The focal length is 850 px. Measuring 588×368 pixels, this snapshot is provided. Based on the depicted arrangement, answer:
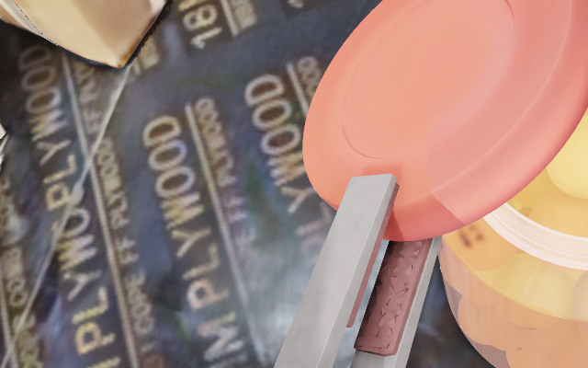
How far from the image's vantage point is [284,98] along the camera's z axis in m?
0.693

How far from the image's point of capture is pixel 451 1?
338 mm

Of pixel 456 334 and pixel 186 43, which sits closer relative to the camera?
pixel 456 334

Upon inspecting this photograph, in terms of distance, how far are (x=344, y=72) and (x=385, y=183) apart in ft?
0.277

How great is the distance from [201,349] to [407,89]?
0.347 m

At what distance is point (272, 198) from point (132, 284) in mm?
126

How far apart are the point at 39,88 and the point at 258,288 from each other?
0.945ft

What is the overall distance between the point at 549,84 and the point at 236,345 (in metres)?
0.389

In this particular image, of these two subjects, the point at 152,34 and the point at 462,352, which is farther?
the point at 152,34

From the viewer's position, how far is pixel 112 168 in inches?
27.63

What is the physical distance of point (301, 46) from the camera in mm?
711

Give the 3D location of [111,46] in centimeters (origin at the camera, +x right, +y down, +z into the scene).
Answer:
(-15.3, -11.5, 71.1)

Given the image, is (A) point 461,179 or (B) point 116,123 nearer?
(A) point 461,179

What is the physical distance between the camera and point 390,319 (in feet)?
0.980

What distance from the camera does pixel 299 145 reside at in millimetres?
671

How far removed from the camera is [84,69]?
2.474 ft

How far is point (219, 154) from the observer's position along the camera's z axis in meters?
0.685

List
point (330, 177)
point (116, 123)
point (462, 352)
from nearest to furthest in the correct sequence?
point (330, 177)
point (462, 352)
point (116, 123)

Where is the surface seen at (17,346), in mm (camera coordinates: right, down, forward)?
(-212, 124, 651)

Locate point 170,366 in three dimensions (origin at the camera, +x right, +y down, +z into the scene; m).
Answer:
(-0.090, 0.132, 0.616)

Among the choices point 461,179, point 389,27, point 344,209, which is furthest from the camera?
point 389,27

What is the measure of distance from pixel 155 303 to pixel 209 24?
254mm

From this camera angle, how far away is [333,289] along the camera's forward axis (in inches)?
11.12
